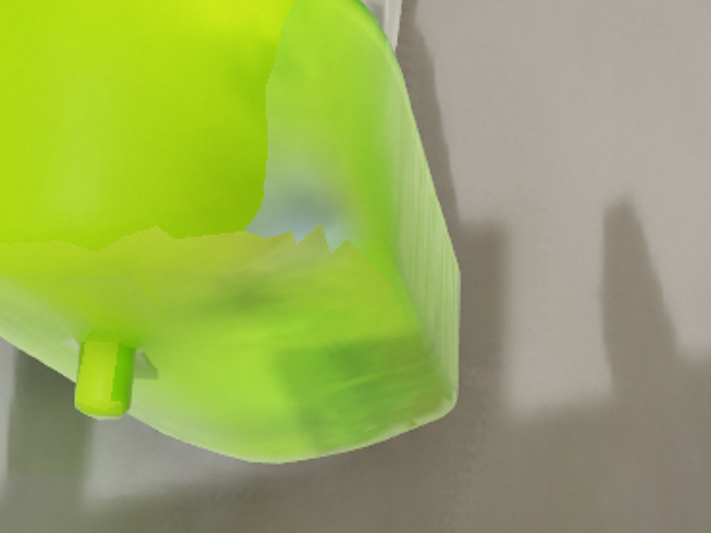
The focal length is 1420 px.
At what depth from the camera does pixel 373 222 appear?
133mm

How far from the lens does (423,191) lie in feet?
0.540

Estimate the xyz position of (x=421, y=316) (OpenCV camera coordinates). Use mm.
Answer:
(8, 6, 163)

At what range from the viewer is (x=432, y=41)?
10.99 inches

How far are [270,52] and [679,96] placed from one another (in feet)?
0.728

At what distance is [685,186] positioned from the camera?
32.1 cm

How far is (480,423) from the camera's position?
270 mm

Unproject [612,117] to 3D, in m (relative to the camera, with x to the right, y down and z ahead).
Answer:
(0.056, -0.033, 0.310)

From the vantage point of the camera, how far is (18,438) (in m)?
0.211

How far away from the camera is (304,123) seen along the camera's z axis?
124 mm

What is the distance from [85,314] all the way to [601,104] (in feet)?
0.648

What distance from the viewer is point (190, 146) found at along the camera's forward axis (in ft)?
0.387

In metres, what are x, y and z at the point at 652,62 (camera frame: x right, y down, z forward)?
(0.068, -0.047, 0.322)

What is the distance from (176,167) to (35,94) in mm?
13

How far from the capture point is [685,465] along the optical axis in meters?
0.304
